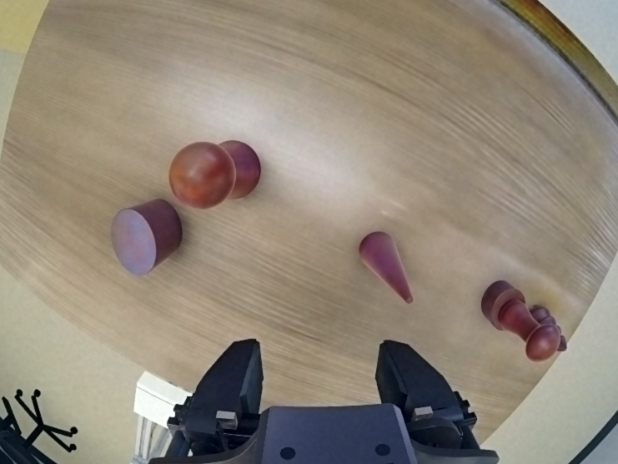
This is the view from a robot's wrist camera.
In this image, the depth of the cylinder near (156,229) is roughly 16.3 cm.
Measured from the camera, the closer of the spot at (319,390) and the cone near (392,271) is the cone near (392,271).
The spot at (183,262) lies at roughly 20.4 cm from the camera.
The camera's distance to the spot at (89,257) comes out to 20.6 cm.
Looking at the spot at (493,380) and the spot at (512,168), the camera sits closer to the spot at (512,168).
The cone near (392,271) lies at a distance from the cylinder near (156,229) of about 13.6 cm.
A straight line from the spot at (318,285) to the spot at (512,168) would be 16.9 cm long.
